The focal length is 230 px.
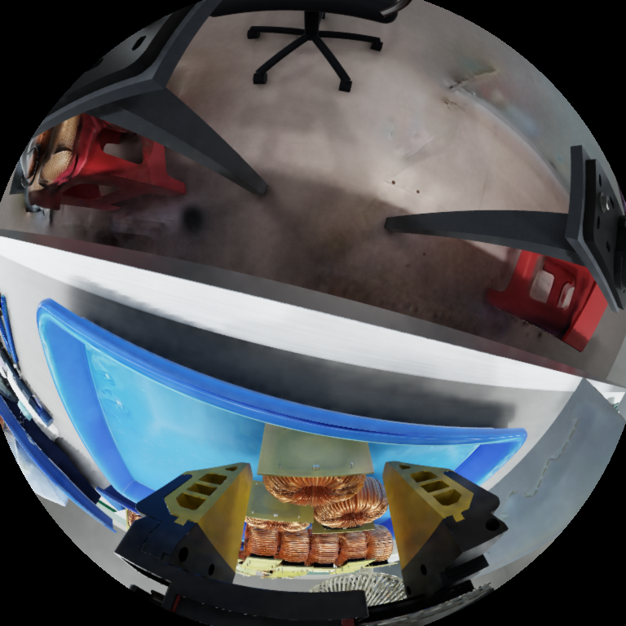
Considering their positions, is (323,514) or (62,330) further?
(323,514)

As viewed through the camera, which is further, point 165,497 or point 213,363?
point 213,363

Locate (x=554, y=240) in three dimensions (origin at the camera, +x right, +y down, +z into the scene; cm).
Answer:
(25.9, -7.7, 13.6)

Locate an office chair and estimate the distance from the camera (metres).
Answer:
(264, 68), 0.443 metres

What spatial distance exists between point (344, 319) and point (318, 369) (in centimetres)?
2.6

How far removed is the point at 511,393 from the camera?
0.112m

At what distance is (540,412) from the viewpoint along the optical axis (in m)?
0.130

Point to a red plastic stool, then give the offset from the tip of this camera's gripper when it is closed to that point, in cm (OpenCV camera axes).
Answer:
(512, 298), offset (78.9, -14.5, 55.9)

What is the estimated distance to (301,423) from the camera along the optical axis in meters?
0.073

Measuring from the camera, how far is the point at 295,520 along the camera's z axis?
0.105 m

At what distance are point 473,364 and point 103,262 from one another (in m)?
0.196

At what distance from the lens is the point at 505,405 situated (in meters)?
0.117

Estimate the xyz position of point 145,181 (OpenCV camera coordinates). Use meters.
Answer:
(-0.486, -0.382, 0.459)

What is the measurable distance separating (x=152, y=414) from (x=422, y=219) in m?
0.579

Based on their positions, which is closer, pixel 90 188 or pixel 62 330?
pixel 62 330

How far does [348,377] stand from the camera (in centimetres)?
9.9

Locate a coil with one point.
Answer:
(256, 545)

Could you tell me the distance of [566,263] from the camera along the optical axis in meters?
0.449

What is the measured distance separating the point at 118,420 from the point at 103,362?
0.057 m

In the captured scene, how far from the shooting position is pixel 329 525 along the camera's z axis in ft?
0.373
